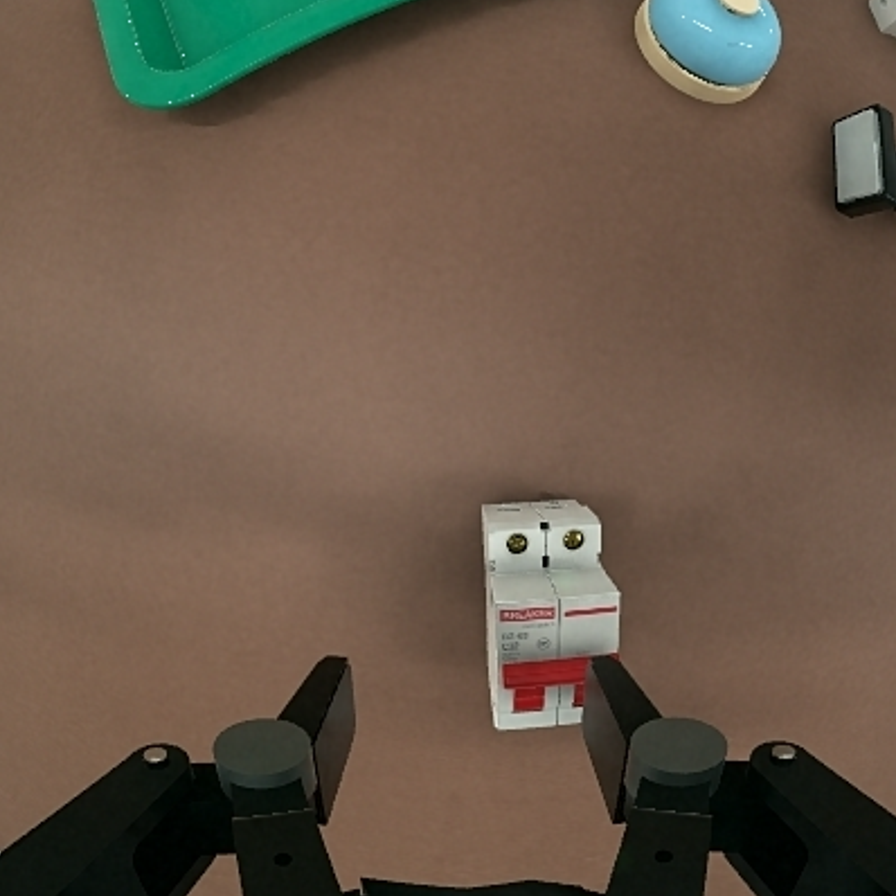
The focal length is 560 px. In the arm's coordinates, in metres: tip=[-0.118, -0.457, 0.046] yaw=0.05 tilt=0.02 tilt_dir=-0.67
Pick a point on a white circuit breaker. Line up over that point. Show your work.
White circuit breaker: pixel (572, 613)
Spot straight below the gripper: (463, 575)
Gap right in the image ≈ 0.030 m
Gap up in the image ≈ 0.012 m (measured in the arm's xy plane; from this camera angle, the point appears below the landing spot)
Image right, in the arm's axes = (cos(yaw), sin(yaw)) = (cos(0.05), sin(0.05)) = (0.999, 0.050)
Image up, in the arm's axes = (-sin(yaw), cos(yaw)) = (-0.050, 0.999)
Move = gap right × image right + gap up × image up = 0.030 × (0.999, 0.050) + 0.012 × (-0.050, 0.999) = (0.029, 0.013) m
Target = tip + move = (-0.118, -0.457) + (0.029, 0.013) = (-0.089, -0.444) m
Length of the move = √(0.029² + 0.013²) = 0.032 m
Already lined up (within 0.02 m)? 0.032 ≥ 0.02, so no
